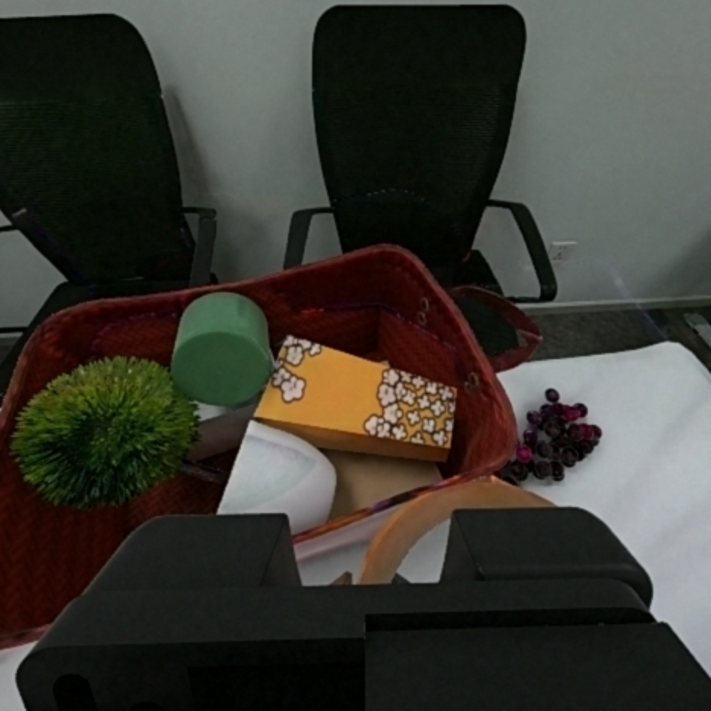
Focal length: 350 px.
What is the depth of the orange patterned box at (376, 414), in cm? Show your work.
Real span ≈ 16.6 cm
Edges: (268, 380), (450, 438)
Apparent span = √((450 − 268)² + (438 − 380)²) = 191 px
Depth = focal length × real span ÷ apparent span = 350 × 16.6 ÷ 191 = 30.4 cm
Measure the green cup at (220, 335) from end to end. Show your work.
Real span ≈ 10.7 cm
Edges: (220, 292), (220, 406)
Apparent span = 406 − 292 = 114 px
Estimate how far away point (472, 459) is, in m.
0.30
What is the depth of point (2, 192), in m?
0.78
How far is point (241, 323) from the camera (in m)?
0.30
